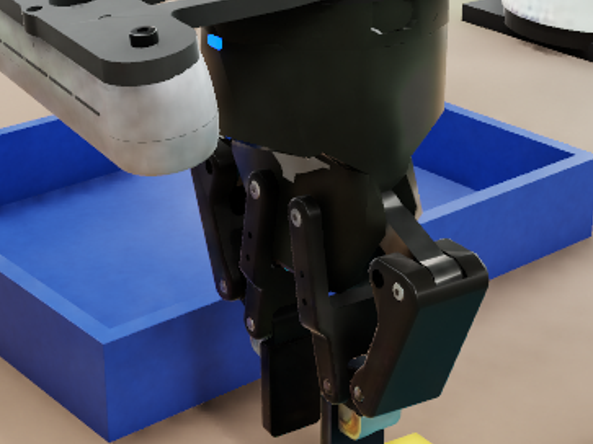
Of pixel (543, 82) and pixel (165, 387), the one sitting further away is pixel (543, 82).
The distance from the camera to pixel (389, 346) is 39.1 cm.
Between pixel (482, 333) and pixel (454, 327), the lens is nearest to pixel (454, 327).
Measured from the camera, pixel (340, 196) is 39.9 cm away.
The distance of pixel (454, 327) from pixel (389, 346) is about 2.0 cm.
